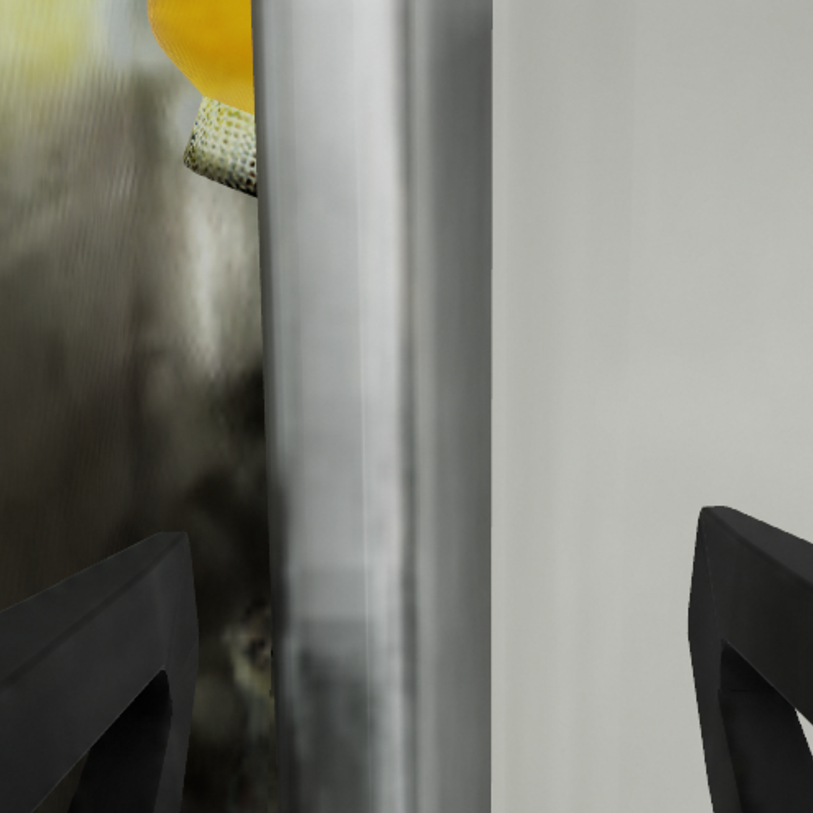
Q1. Where do I need to move, side to side and up and down, to be pointing at the spot at (0,603)? [millimetres] Leave out the unit. Positive means right and down.
A1. -72, 57

Q2. Looking at this frame, should the TCP go left to align with the spot at (145,347)?
A2. Yes

Q3. 31 mm forward along the gripper axis — would that still leave it short of the spot at (0,603)?
A3. Yes

Q4. Question for the scene: gripper goes 400 mm ahead in its facing direction — is the spot at (145,347) still beyond it?
A4. No

Q5. How far is the spot at (206,413) from me, looking through this camera? [millimetres] Leave out the unit.
A5. 338

Q6. L/R offset to the spot at (206,413) from the tips? [millimetres] Leave out the unit. Count right as positive.
A6. -56

